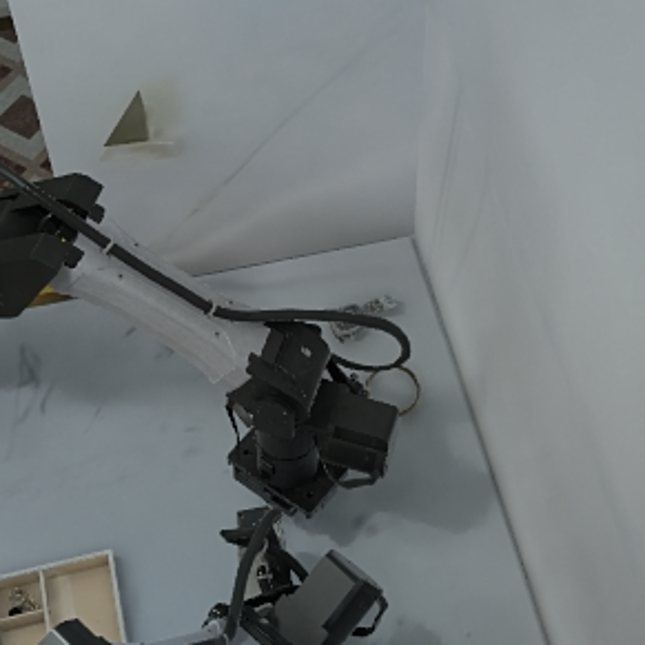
**Question:** What's the camera's distance to the point at x=233, y=637? Answer in cm.
**Answer:** 100.4cm

**Question:** farther from camera: the point at x=56, y=586 than the point at x=149, y=284? Yes or no?
**Answer:** Yes

**Question:** What's the spatial distance between the point at x=147, y=284 and the point at x=105, y=295? Answer in cm.
**Answer:** 3.5cm

**Question:** what depth is the point at x=147, y=284 at
Answer in cm.
**Answer:** 110.4cm

**Question:** Say the depth of the point at x=291, y=561. Answer in cm.
**Answer:** 119.7cm

**Question:** How far is the point at x=142, y=280 from where the picture was taken? Answer in cm.
**Answer:** 110.3cm

**Question:** In this picture, how far from the camera is the point at x=105, y=295? Answer in cm.
**Answer:** 110.7cm

**Question:** Distance, the point at x=56, y=586 to the point at x=142, y=280? Answer in cm.
**Answer:** 38.9cm

